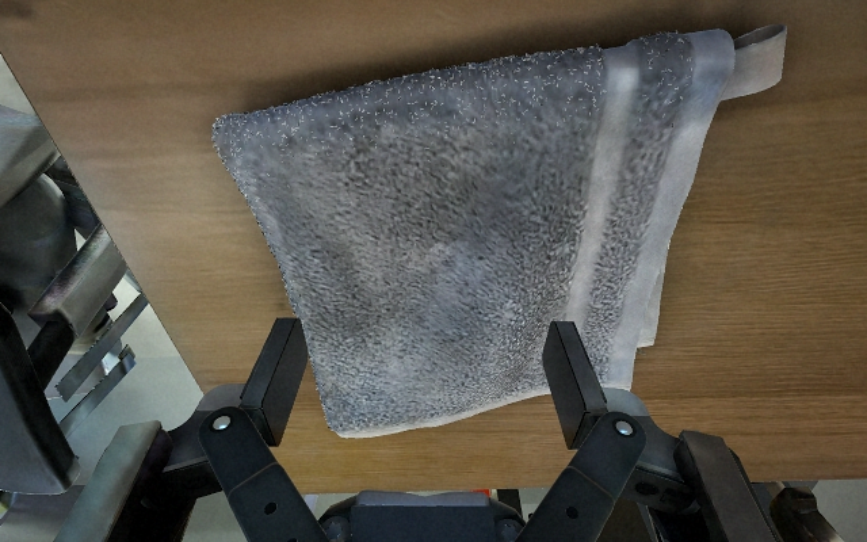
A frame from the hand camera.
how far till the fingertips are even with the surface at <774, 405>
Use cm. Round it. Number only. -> 4
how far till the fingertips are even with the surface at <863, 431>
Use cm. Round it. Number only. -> 4
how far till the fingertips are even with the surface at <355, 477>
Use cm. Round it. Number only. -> 4
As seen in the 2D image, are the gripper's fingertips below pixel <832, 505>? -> no
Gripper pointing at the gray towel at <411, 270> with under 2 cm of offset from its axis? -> yes
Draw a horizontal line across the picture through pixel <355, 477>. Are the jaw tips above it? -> yes
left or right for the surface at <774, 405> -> right
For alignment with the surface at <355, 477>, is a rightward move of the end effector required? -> no
